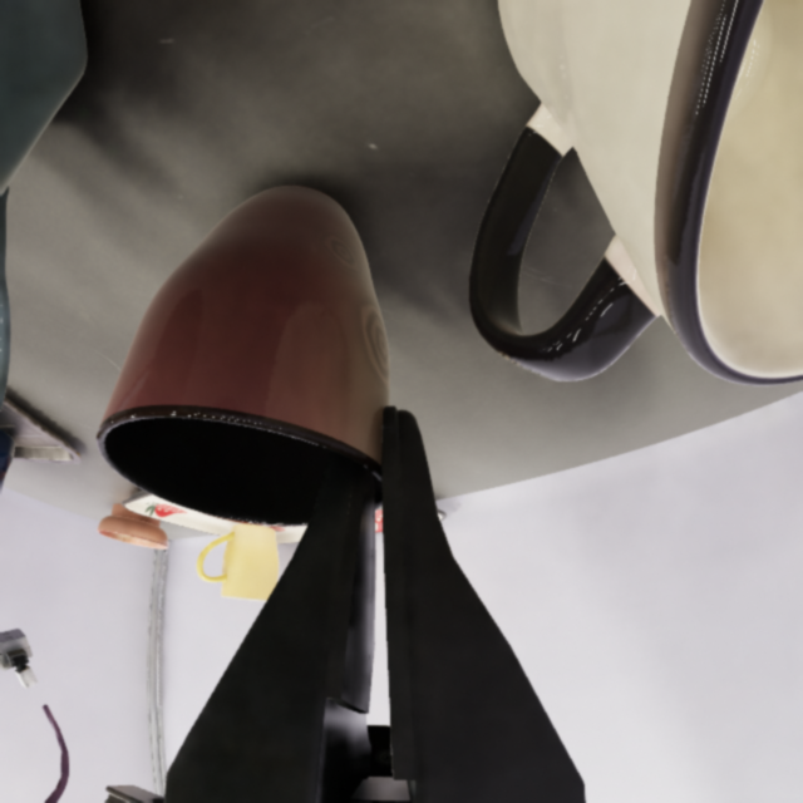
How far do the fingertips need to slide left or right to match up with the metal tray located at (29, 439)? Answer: 36.6cm to the left
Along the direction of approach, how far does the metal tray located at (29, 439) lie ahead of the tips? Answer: ~11.3cm
